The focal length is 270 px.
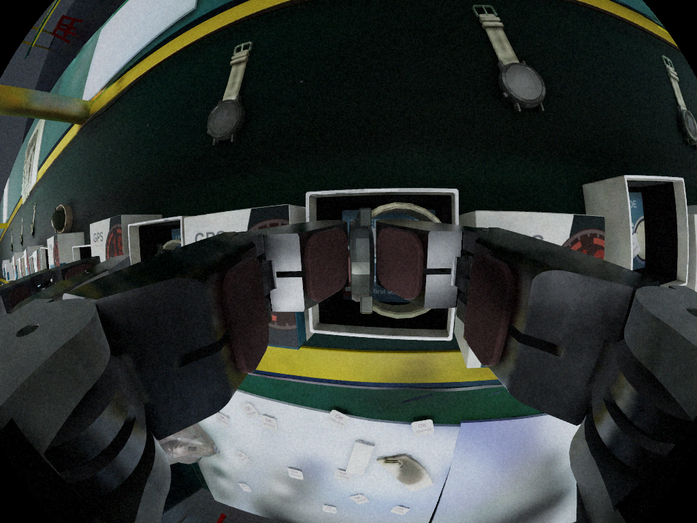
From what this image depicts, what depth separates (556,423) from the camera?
19.0 centimetres

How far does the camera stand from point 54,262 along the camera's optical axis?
29.9cm

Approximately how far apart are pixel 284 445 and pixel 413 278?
0.931ft

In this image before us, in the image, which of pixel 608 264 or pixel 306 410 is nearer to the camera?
pixel 608 264

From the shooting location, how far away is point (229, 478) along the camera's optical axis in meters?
0.312

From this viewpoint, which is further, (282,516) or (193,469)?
(193,469)

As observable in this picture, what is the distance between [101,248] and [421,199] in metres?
0.358

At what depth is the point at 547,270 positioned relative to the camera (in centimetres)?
4.6

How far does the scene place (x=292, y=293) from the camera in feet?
0.357

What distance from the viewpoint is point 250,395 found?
0.874ft

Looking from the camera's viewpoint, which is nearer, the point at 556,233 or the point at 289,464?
the point at 556,233

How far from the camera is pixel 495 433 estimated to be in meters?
0.208

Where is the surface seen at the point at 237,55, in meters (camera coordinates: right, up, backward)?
(-0.124, 0.230, -0.224)

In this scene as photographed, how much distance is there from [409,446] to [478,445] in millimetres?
74

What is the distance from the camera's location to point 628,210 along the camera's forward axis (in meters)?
0.116

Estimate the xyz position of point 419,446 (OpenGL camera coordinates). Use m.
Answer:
(0.073, -0.191, -0.228)

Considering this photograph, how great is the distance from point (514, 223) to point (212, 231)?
0.206 m
